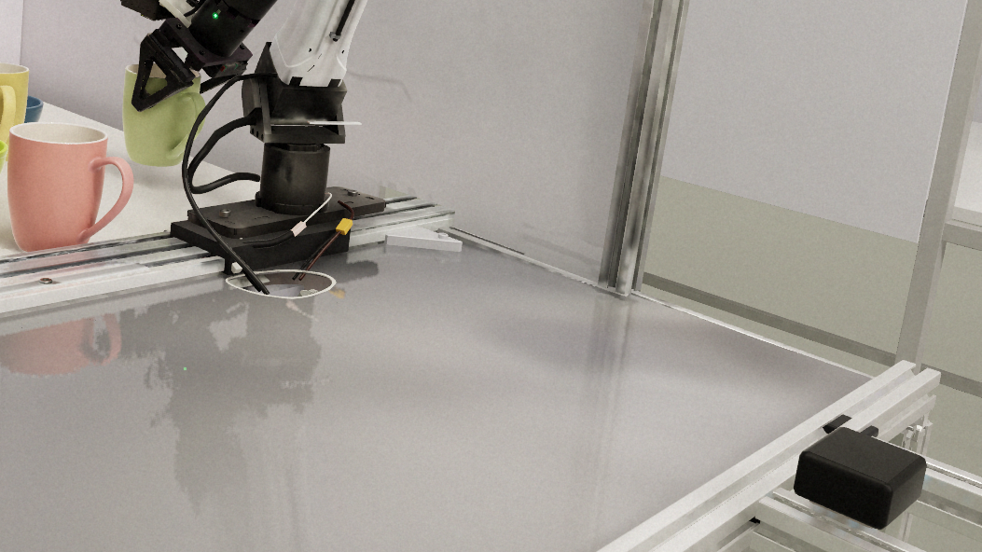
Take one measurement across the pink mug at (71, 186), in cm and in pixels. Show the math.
Actual span ≈ 10.8 cm
Endpoints: (7, 186), (133, 186)
Apparent span = 133 - 7 = 126 px
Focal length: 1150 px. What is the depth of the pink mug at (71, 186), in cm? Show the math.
Distance from the camera = focal length * actual span / apparent span = 1150 * 10.8 / 126 = 98.6 cm
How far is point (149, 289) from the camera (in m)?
0.935
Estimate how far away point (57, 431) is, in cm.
67.8
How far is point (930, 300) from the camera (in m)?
1.670
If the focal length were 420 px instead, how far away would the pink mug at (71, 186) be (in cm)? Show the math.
Distance from the camera = focal length * actual span / apparent span = 420 * 10.8 / 126 = 36.0 cm
